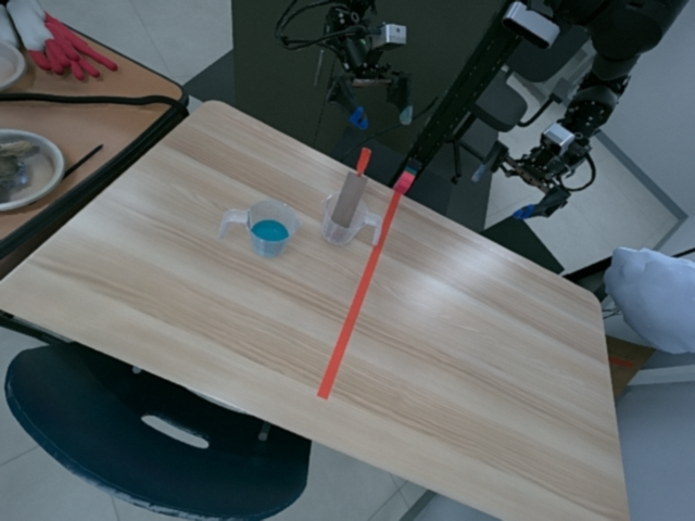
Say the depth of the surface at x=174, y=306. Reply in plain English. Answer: 507 mm.
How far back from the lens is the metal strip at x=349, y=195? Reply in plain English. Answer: The metal strip at x=349, y=195 sits about 617 mm away.
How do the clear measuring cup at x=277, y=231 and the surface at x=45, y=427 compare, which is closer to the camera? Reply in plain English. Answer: The surface at x=45, y=427, by the look of it.
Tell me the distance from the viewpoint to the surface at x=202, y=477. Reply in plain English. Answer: I'd say 400 mm.
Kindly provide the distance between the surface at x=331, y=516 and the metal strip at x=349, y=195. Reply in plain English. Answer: 1134 mm or so.
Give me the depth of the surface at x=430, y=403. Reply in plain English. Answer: About 564 mm.
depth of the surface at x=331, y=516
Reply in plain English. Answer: About 1046 mm.
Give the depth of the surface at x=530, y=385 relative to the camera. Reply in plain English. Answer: The depth is 647 mm.
